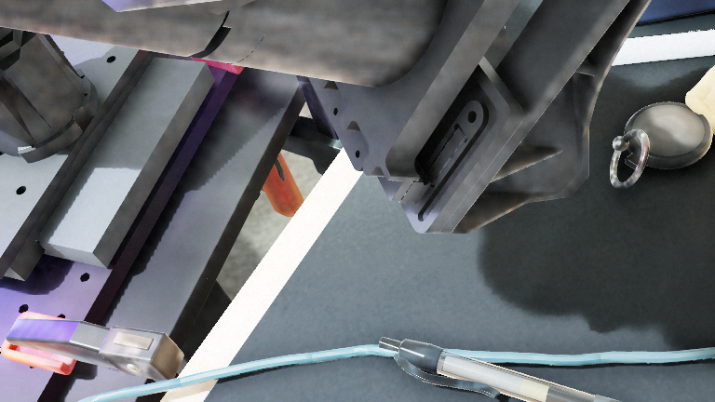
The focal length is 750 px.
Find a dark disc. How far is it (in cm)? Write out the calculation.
Position in the image: (669, 140)
Edges: (612, 156), (708, 120)
Span in pixels = √((708 - 612)² + (156 - 120)²) = 103 px
Actual span ≈ 4.6 cm
Distance = focal length × actual span / span in pixels = 750 × 4.6 / 103 = 33.5 cm
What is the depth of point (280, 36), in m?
0.176
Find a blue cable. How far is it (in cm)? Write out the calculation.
Position in the image: (177, 385)
Edges: (93, 395), (385, 348)
Span in pixels = √((385 - 93)² + (395 - 348)²) = 296 px
Actual span ≈ 12.8 cm
Distance = focal length × actual span / span in pixels = 750 × 12.8 / 296 = 32.4 cm
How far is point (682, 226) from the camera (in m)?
0.323
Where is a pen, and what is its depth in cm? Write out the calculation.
Position in the image: (525, 386)
Edges: (492, 397), (501, 367)
Span in pixels = √((501 - 492)² + (397 - 367)²) = 31 px
Actual span ≈ 1.2 cm
Distance = focal length × actual span / span in pixels = 750 × 1.2 / 31 = 29.0 cm
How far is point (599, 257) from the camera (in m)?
0.323
